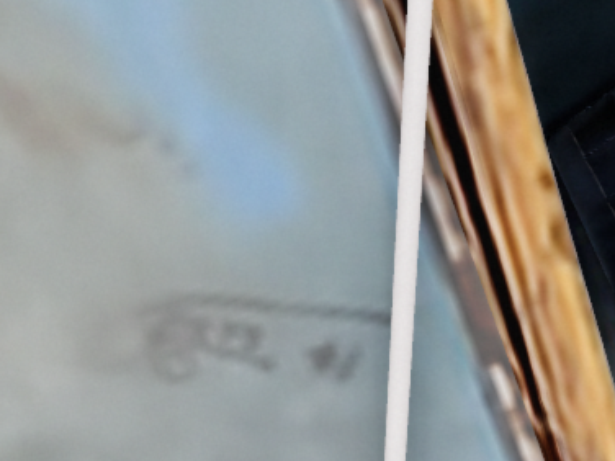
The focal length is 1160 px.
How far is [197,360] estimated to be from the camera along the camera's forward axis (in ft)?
0.44

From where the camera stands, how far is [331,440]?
139 millimetres

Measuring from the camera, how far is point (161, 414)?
0.454 ft

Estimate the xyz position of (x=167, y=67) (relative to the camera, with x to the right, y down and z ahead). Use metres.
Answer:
(-0.014, -0.017, 0.122)

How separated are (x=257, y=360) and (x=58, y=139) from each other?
0.110 feet

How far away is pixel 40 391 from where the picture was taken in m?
0.14

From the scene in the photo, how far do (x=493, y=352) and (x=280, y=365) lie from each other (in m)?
0.03

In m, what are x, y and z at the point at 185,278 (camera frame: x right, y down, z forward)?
(-0.014, 0.005, 0.131)

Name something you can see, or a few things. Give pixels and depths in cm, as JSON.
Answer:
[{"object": "long white tube", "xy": [408, 231], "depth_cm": 12.5}]

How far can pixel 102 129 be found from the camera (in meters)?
0.12

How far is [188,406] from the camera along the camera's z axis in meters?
0.14

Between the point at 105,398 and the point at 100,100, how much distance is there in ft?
0.12

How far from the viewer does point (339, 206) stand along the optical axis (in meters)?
0.13

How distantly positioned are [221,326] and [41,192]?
0.081 ft

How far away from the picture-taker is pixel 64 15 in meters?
0.12
